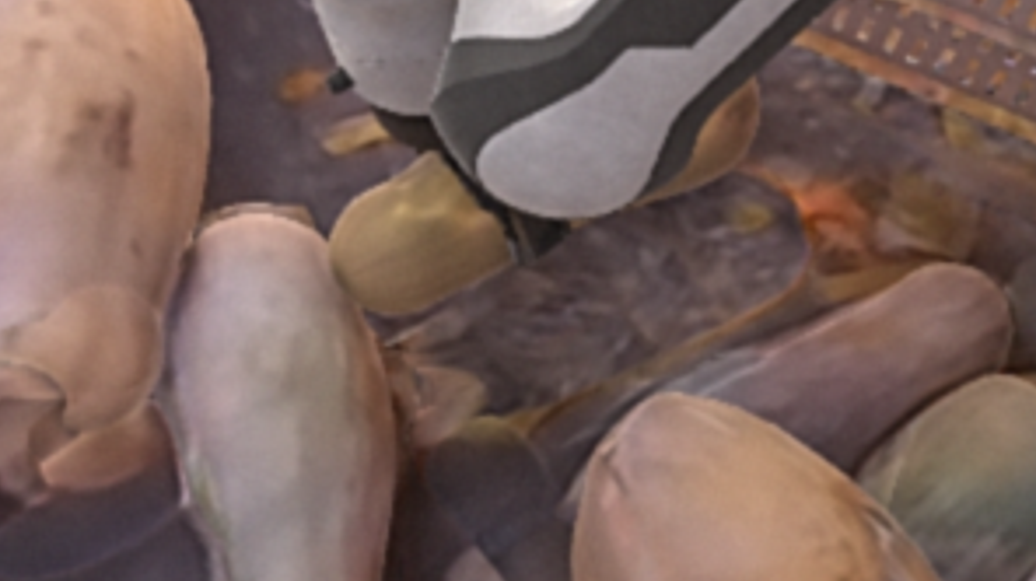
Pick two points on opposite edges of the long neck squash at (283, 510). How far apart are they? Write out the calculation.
True size: about 9.6 cm
Endpoints: (217, 536), (395, 468)
Size in the image = sqrt((395 - 217)^2 + (536 - 468)^2) = 191 px
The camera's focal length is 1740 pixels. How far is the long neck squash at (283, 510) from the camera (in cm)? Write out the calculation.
Distance = focal length * true size / size in the image = 1740 * 9.6 / 191 = 87.5 cm
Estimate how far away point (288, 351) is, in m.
0.887
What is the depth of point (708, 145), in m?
0.969
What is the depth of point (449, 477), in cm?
91.7
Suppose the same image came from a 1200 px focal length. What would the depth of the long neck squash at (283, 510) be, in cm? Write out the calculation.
Distance = focal length * true size / size in the image = 1200 * 9.6 / 191 = 60.3 cm
